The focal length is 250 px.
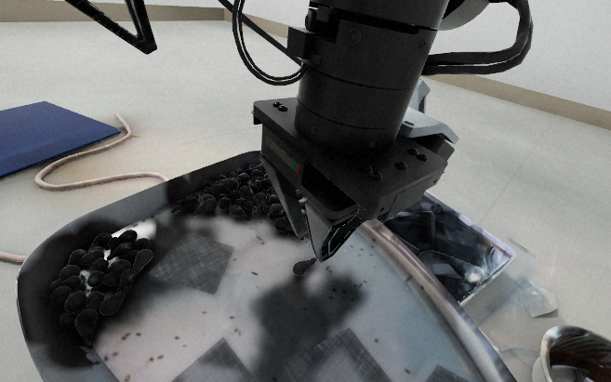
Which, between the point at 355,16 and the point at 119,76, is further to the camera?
the point at 119,76

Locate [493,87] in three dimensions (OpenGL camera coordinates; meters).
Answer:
(1.159, 0.635, -1.473)

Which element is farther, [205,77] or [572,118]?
[572,118]

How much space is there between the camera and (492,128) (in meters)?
1.046

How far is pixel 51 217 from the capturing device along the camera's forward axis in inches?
16.77

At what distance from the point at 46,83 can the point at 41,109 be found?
20.5 centimetres

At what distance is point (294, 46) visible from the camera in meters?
0.108

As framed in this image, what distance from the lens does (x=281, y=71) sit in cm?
123.7

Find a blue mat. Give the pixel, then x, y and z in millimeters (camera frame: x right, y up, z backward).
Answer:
(21, 142), at (-573, 100, -547)

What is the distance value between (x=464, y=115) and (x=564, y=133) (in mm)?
520

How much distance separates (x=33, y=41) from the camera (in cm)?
103.9

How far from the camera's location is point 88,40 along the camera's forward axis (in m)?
1.155

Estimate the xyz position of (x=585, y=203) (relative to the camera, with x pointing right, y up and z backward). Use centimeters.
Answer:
(79.9, -3.4, -68.1)

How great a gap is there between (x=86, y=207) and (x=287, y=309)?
43.8 centimetres

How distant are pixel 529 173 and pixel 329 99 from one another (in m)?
0.974

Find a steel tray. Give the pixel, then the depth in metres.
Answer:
[362,274], 0.229 metres

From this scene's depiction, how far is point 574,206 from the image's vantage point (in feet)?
2.160

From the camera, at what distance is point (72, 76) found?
0.839 m

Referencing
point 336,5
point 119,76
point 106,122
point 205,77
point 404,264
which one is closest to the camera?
point 336,5
